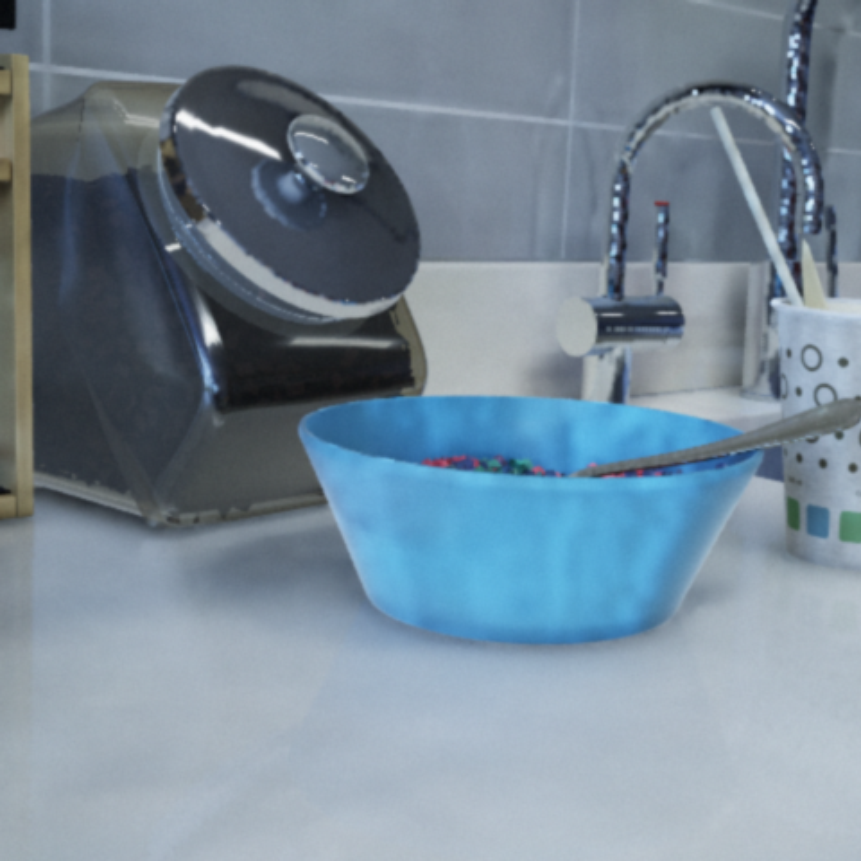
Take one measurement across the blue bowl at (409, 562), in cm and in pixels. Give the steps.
Actual span: about 13.8 cm
Opposite edges: (333, 513), (722, 527)
Span in the image = sqrt((722 - 333)^2 + (527 - 513)^2) = 389 px
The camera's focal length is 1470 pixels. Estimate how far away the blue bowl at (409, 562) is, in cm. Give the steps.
Distance = focal length * actual span / span in the image = 1470 * 13.8 / 389 = 52.1 cm
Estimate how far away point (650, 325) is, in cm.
101.9
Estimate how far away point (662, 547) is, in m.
0.510
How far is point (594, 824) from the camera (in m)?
0.377
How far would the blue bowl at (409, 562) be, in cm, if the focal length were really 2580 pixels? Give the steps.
Distance = focal length * actual span / span in the image = 2580 * 13.8 / 389 = 91.5 cm
